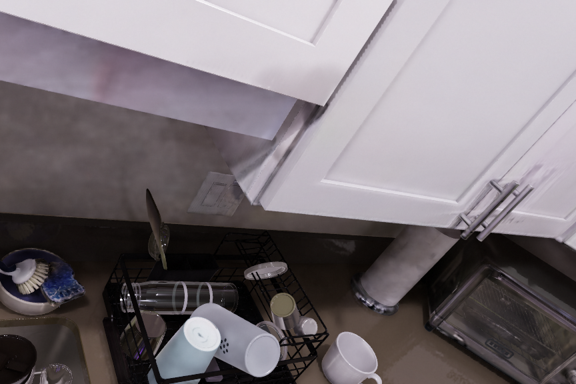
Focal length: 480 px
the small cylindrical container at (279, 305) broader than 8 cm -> No.
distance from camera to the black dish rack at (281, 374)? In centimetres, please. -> 100.8 cm.
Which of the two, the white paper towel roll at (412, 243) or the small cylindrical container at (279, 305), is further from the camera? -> The white paper towel roll.
